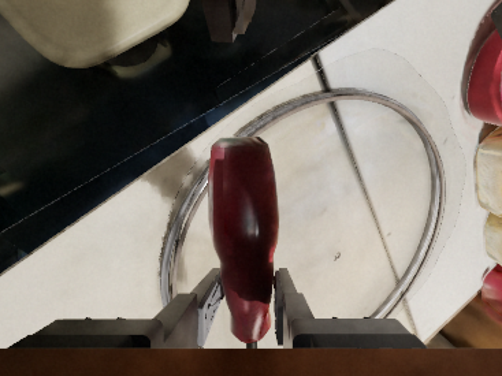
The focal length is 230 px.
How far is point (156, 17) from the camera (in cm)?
42.6
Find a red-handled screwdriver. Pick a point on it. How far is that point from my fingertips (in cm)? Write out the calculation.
Where the fingertips would meet: at (249, 284), depth: about 12.2 cm
Red-handled screwdriver: at (246, 275), depth: about 9.6 cm
Forward = object depth - fingertip depth = 9.6 - 12.2 = -2.6 cm
Right of the fingertips: about 0.1 cm
Down from the fingertips: about -1.3 cm
Distance = sqrt(forward^2 + right^2 + down^2) = sqrt((-2.6)^2 + 0.1^2 + (-1.3)^2) = 2.9 cm
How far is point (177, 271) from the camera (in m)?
0.210
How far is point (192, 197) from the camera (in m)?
0.197
